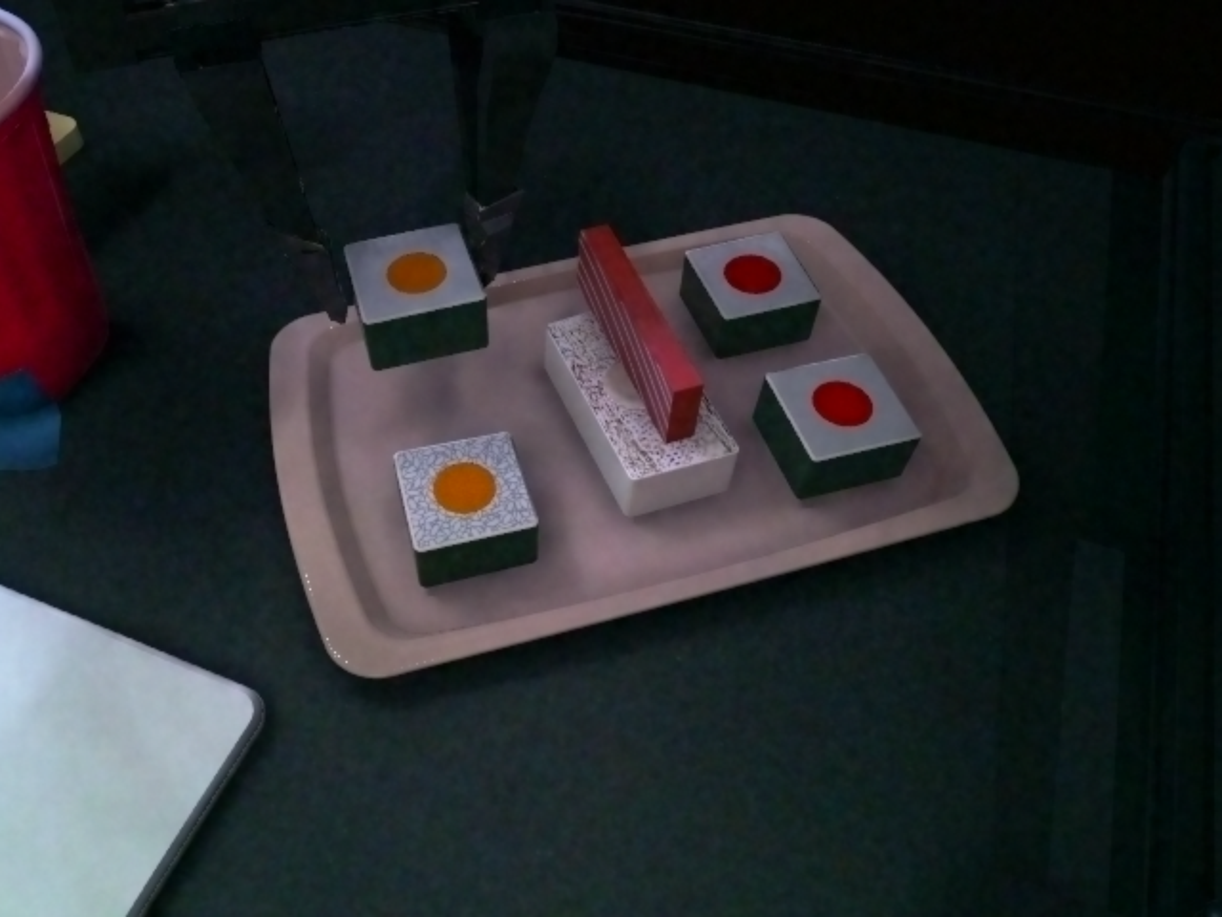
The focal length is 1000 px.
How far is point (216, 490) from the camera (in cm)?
32.8
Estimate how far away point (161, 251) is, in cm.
40.0
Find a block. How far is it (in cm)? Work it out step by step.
Location: (455, 533)
Opposite edges: (453, 441), (484, 575)
Span in pixels = √((484 - 453)² + (575 - 441)²) = 138 px
Physical span ≈ 4.1 cm
Distance = focal length · physical span / span in pixels = 1000 · 4.1 / 138 = 29.7 cm
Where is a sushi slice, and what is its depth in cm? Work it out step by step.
Location: (768, 283)
Opposite edges: (687, 308), (813, 281)
Span in pixels = √((813 - 687)² + (308 - 281)²) = 129 px
Physical span ≈ 4.4 cm
Distance = focal length · physical span / span in pixels = 1000 · 4.4 / 129 = 34.1 cm
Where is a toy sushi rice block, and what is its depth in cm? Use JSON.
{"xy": [661, 470], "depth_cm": 29.7}
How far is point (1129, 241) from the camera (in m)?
0.396
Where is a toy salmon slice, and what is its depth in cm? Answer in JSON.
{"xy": [657, 381], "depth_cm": 29.4}
